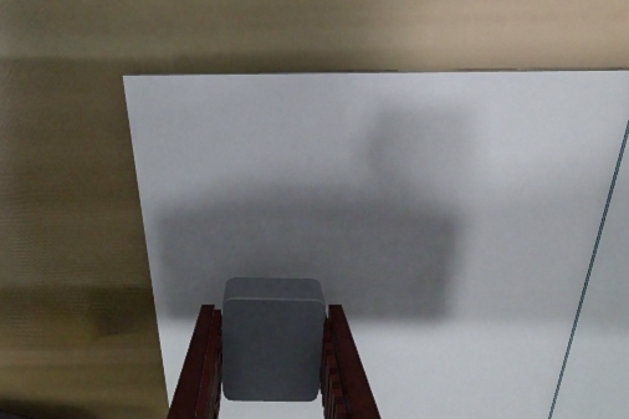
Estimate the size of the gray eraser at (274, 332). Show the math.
Real size ≈ 3.6 cm
Edge pixels: (274, 278), (274, 401)
Size in the image = 401 − 278 = 123 px
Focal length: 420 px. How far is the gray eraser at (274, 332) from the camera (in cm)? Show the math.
Depth = focal length × real size ÷ size in the image = 420 × 3.6 ÷ 123 = 12.3 cm
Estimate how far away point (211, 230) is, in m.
0.14
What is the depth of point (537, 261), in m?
0.14
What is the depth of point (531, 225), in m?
0.14
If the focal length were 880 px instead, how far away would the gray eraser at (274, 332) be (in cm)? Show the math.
Depth = focal length × real size ÷ size in the image = 880 × 3.6 ÷ 123 = 25.8 cm
